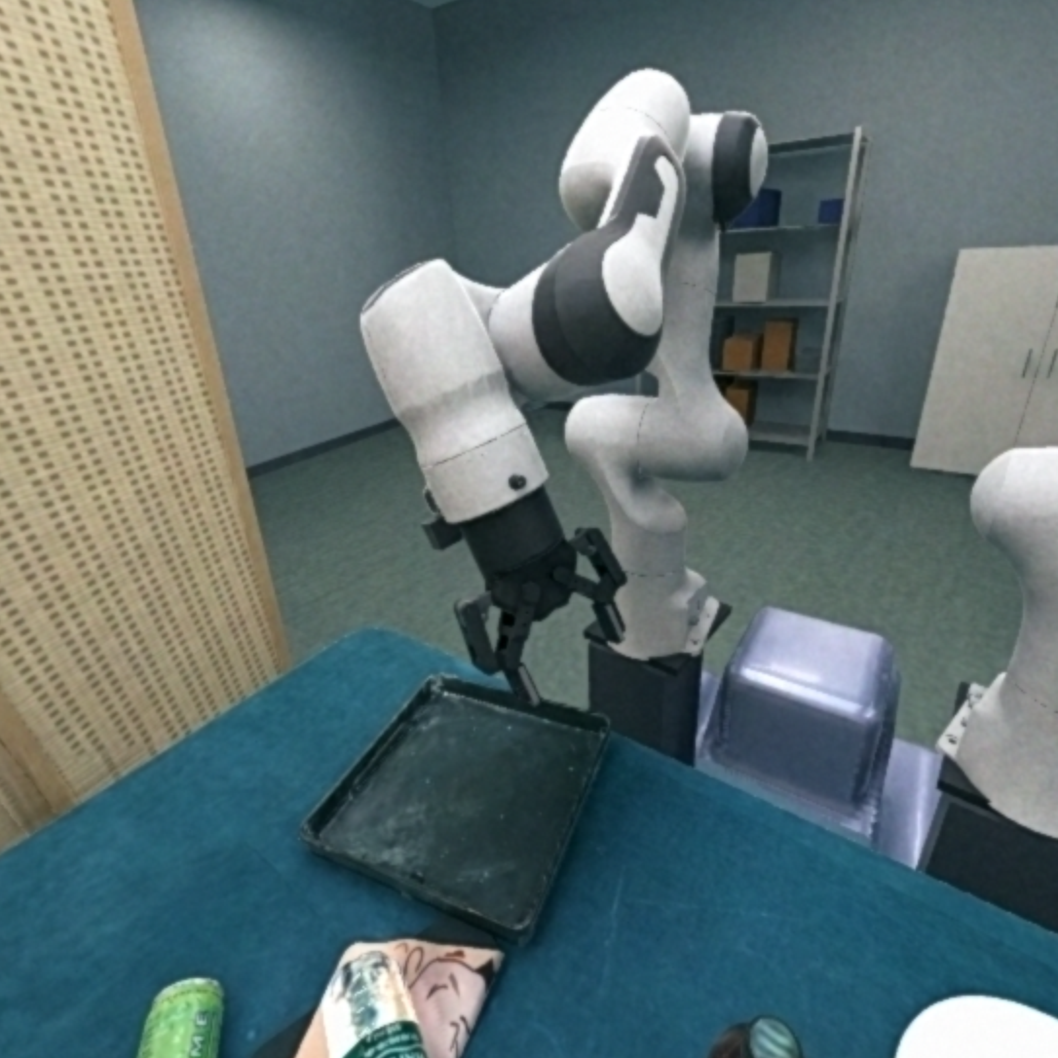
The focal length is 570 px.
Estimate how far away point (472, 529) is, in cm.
42.8
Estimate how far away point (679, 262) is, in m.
0.728
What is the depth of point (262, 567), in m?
1.172
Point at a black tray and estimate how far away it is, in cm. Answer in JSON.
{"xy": [480, 858], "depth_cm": 61.0}
